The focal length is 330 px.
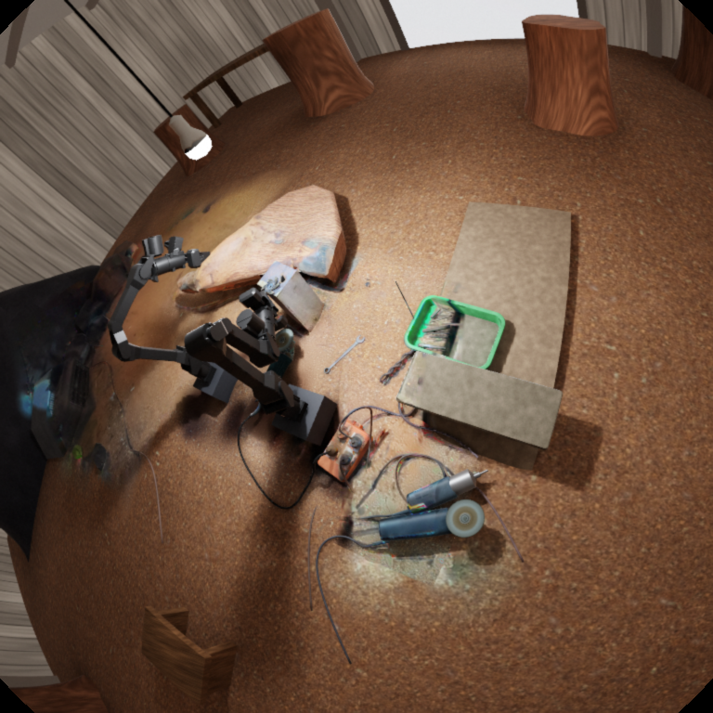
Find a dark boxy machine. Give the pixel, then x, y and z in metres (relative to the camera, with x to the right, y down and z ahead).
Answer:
(70, 392), at (-2.026, 0.253, 1.716)

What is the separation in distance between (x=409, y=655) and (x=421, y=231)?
1.409 m

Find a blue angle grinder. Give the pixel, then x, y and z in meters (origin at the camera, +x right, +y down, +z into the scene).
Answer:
(471, 517), at (0.270, 0.380, 0.685)

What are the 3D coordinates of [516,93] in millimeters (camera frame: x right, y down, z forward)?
(979, -1609, 1403)

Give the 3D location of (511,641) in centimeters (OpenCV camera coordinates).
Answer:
(39.0, 71.9, 55.1)

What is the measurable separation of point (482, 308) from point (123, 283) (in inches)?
98.82

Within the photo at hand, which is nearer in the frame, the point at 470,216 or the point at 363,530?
the point at 363,530

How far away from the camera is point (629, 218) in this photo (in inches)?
33.57

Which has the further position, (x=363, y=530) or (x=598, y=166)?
(x=598, y=166)

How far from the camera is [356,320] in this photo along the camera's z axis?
1127mm

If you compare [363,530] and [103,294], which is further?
[103,294]

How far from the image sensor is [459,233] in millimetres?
1124

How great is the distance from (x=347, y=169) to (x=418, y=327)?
112.3cm

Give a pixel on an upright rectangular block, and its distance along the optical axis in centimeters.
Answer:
(291,299), 106.8 centimeters

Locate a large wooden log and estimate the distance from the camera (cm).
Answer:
(310, 242), 114.4 cm

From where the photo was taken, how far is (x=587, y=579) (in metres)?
0.547

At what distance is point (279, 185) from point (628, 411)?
2023 millimetres

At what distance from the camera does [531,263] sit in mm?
928

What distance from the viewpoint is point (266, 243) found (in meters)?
1.280

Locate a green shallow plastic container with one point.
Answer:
[469,334]

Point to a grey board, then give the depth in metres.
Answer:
(445, 397), 0.787 metres

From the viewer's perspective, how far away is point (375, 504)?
0.857m

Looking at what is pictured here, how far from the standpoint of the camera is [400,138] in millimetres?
1550
